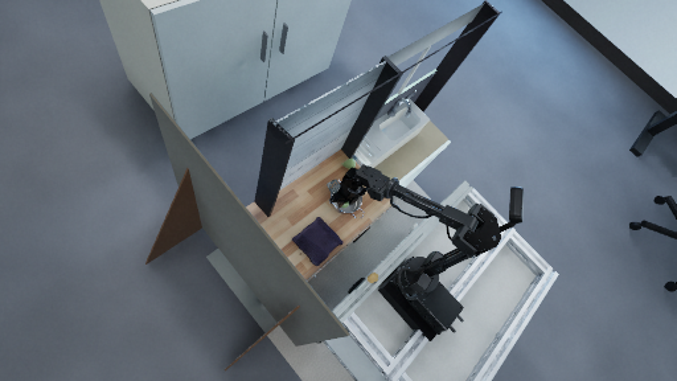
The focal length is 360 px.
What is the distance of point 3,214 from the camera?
4.189ft

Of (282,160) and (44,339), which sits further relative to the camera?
(44,339)

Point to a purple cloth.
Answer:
(320,236)

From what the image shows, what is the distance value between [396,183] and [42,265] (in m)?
1.278

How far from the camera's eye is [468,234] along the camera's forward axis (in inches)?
26.66

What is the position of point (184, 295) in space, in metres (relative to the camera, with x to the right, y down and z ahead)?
(-0.571, 0.389, 1.323)

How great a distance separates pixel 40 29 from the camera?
1.619 meters

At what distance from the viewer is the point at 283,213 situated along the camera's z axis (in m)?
1.012

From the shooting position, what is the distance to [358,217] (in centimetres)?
107.0

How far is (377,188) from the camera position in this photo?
76.1 centimetres

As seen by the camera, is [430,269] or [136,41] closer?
[430,269]

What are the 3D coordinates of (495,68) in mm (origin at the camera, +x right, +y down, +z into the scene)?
(1049, -819, 2391)

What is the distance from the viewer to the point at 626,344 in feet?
5.741

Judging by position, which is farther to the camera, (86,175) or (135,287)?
(86,175)

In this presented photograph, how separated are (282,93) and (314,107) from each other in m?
1.170

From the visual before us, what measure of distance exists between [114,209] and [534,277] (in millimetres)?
1558

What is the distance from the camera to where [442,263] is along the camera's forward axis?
0.840 m

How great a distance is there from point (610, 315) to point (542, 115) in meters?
1.228
